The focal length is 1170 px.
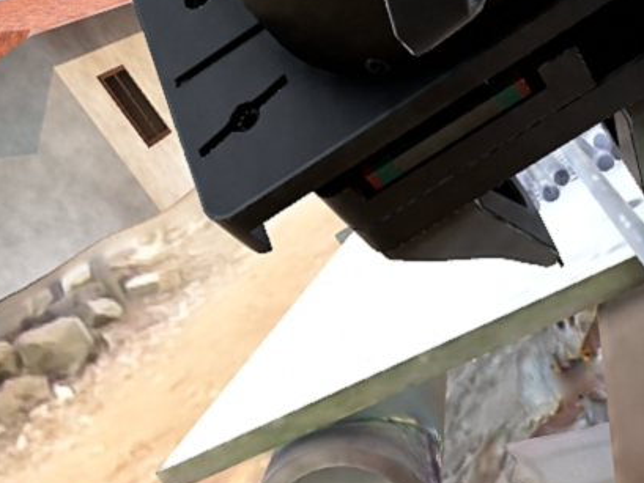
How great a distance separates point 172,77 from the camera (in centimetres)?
20.8

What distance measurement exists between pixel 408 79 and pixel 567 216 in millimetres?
203

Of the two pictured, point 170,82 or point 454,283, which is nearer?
point 170,82

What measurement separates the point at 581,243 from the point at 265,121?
0.17 meters

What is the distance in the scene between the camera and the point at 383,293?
0.42m

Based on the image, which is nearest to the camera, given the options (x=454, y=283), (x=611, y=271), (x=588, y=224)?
(x=611, y=271)

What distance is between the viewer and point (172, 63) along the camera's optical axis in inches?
8.24

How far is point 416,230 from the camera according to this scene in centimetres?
20.0

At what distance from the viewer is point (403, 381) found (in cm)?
33.1

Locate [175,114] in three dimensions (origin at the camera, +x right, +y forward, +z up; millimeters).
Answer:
(-24, 203, 21)

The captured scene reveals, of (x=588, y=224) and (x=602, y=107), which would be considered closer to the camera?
(x=602, y=107)

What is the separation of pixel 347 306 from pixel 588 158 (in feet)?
0.34

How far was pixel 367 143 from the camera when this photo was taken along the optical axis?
183 mm

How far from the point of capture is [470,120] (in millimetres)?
184

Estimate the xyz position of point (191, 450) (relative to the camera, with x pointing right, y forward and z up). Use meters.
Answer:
(-0.040, 0.369, -0.065)

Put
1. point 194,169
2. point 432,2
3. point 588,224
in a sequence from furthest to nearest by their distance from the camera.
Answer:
point 588,224
point 194,169
point 432,2

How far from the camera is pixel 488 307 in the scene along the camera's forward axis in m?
0.33

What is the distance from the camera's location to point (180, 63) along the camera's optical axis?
20.8cm

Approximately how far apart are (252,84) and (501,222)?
53mm

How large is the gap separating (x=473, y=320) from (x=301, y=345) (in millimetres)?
103

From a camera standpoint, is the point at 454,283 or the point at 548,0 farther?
the point at 454,283

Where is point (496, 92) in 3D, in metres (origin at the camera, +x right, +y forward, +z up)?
(0.027, 0.182, 0.023)

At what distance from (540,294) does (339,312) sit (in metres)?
0.13
